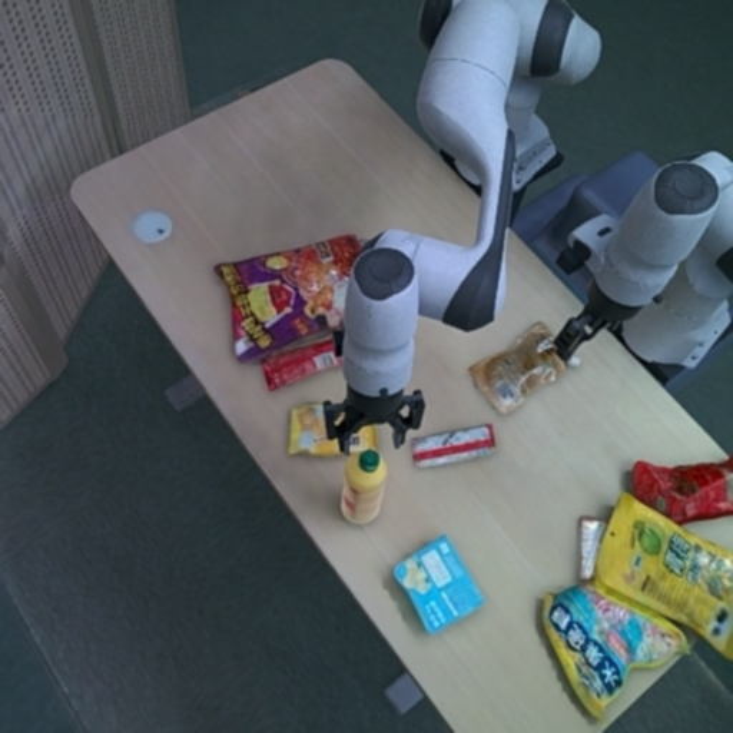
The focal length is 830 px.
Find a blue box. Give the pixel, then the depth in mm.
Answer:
(434,577), 1308 mm

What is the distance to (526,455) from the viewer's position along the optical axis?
1.459m

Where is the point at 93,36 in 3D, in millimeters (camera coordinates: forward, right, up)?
(1833, -604, 731)

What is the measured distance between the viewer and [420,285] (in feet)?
3.261

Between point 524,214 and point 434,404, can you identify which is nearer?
point 434,404

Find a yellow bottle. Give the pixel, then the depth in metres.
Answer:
[365,486], 1.218 metres

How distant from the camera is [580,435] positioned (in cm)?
148.6

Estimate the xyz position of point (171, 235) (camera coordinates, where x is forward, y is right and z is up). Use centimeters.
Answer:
(160.9, -38.0, 25.5)

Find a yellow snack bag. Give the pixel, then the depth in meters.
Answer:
(685, 596), 1.318 meters

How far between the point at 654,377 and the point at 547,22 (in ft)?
2.399

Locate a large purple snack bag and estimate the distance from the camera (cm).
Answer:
(307, 301), 151.5 cm

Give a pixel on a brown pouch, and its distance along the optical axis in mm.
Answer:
(501, 372), 1510 mm

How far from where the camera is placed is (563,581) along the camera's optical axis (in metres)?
1.361

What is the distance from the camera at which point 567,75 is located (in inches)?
55.54

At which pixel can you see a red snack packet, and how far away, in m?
(307, 357), 1.493 m

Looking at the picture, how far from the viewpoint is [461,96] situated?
1.010 metres

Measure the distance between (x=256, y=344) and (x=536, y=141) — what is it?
2.319ft

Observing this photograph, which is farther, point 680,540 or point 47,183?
point 47,183

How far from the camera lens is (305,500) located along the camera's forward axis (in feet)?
4.553

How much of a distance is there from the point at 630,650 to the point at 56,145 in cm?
155.2

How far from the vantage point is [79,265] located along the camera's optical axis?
215.7cm

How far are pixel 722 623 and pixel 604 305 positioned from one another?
60.0cm

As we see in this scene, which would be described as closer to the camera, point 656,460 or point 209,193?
point 656,460
